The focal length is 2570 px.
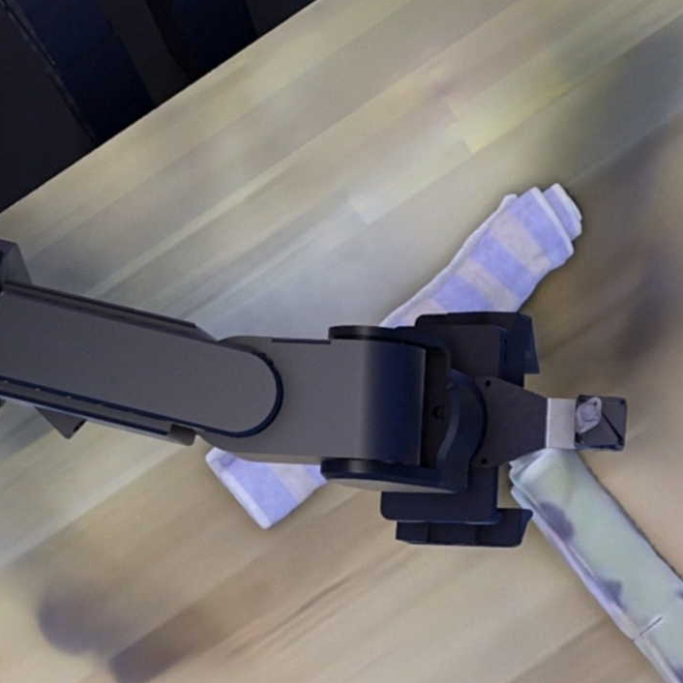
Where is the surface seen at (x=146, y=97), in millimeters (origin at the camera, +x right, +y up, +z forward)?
(-144, 180, 1888)

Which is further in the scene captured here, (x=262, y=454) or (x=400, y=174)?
(x=400, y=174)

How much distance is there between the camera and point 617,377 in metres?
1.528

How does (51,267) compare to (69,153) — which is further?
(69,153)

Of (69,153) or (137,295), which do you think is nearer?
(137,295)

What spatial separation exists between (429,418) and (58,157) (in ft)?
2.869

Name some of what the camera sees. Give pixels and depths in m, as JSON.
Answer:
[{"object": "green patterned rolled towel", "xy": [543, 475], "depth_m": 1.484}]

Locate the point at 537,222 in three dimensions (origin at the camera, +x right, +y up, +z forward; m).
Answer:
(0.115, 0.070, 1.505)

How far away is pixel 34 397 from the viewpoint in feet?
4.122

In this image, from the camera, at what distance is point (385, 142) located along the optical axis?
5.127 feet

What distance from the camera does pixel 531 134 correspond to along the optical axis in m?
1.558

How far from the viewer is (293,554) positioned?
1.522m

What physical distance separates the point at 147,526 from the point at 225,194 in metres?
0.207

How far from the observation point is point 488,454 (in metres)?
1.314

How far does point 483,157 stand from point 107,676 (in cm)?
38.4

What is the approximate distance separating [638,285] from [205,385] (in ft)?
1.281

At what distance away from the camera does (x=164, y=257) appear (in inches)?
61.38

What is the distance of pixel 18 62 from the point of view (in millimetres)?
2106
